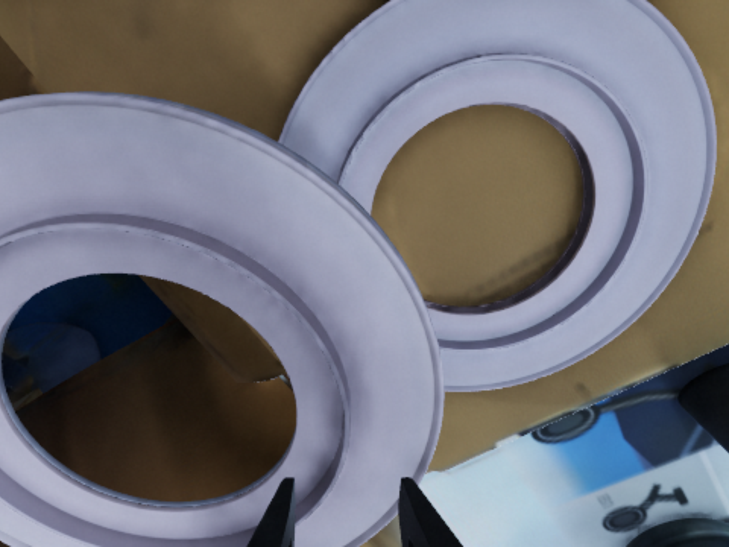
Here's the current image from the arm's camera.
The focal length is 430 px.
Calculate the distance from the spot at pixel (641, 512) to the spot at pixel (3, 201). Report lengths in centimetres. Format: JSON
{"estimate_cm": 40.1}
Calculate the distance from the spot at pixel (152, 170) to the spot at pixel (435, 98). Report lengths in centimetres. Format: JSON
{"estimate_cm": 12.1}
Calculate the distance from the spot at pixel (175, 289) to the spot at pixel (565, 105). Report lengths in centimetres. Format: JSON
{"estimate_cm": 20.9}
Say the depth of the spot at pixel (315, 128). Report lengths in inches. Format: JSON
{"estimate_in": 7.2}
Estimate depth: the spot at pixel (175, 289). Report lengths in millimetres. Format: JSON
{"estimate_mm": 230}
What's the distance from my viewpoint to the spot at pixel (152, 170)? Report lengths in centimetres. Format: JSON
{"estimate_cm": 10.6}
